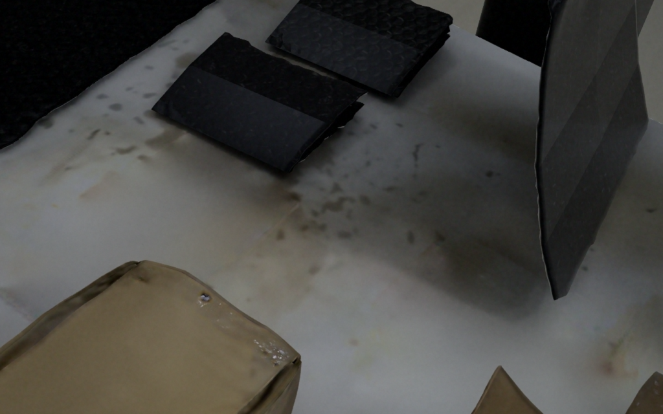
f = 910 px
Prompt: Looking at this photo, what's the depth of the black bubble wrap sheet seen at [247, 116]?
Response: 714mm

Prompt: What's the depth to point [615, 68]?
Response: 696mm

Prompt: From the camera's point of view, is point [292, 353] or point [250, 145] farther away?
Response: Point [250, 145]

